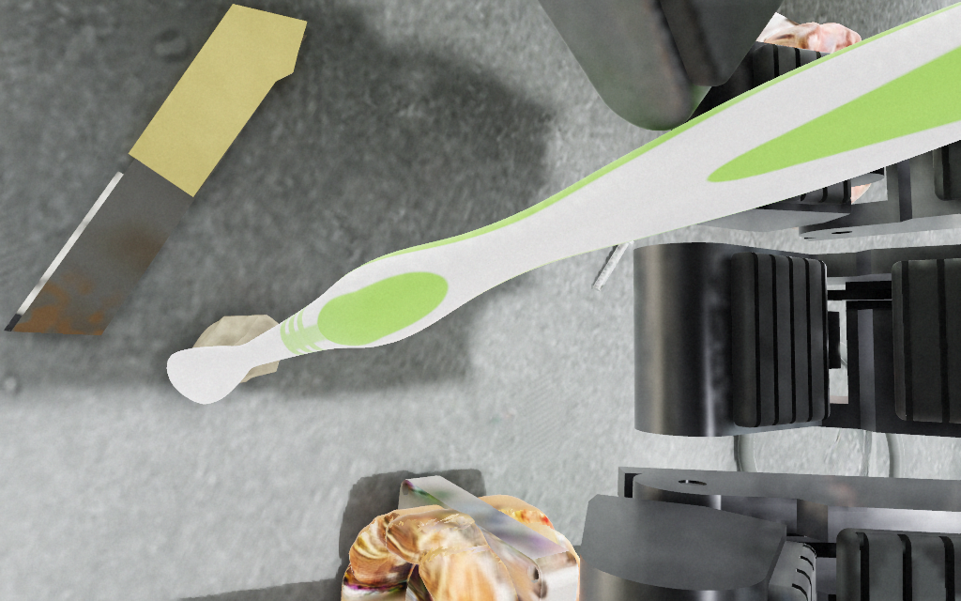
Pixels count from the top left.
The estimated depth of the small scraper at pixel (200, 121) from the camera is 17.5cm.
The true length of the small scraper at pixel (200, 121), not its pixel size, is 9.9cm.
